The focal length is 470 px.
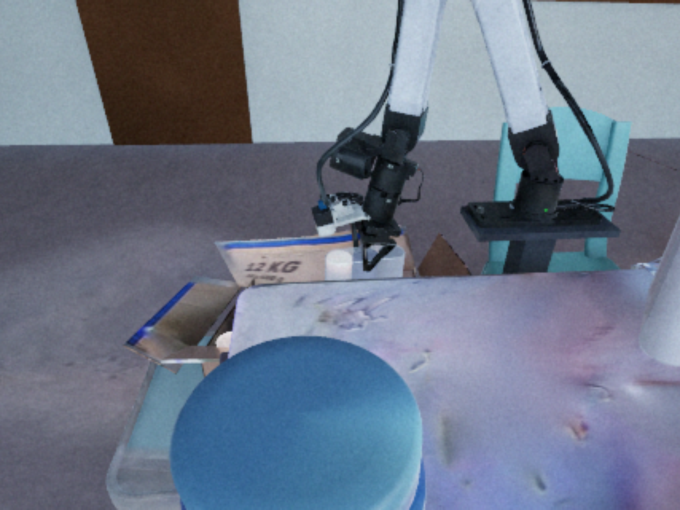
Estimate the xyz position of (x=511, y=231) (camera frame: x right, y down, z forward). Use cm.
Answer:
(25.8, -3.5, 68.6)

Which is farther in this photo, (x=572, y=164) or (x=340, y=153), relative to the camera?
(x=572, y=164)

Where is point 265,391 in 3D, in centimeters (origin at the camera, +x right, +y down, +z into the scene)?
(-2.8, 5.0, 17.4)

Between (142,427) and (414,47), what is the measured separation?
2.817 feet

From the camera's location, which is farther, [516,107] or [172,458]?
[516,107]

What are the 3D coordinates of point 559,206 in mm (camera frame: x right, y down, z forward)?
(344, -76, 714)

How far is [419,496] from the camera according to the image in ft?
0.555

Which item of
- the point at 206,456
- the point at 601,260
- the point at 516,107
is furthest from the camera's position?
the point at 601,260

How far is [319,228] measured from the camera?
0.784m

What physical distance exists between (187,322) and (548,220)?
672 millimetres

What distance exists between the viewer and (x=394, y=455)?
0.496 feet

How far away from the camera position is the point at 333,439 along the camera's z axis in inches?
6.15

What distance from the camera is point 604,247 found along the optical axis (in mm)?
1264

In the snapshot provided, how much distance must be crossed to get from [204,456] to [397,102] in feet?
2.025

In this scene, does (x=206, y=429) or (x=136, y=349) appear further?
(x=136, y=349)

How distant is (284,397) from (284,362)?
18mm

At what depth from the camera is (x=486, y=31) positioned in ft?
1.980

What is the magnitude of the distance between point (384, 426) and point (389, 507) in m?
0.026

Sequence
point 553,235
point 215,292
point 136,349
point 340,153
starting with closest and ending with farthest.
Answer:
point 553,235, point 340,153, point 136,349, point 215,292

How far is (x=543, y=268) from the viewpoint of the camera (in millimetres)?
748

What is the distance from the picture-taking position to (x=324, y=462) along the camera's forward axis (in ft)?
0.489

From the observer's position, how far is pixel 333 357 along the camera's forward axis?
7.42 inches
